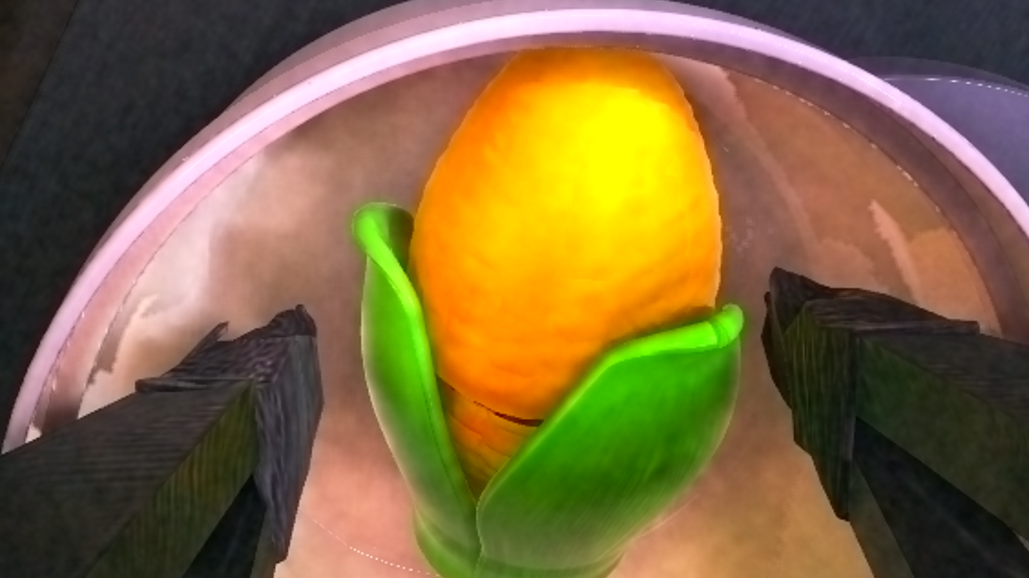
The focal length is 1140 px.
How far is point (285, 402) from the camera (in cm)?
12.7
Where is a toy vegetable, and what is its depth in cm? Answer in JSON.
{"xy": [484, 533], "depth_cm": 14.0}
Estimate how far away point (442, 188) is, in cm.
12.9
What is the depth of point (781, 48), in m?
0.104
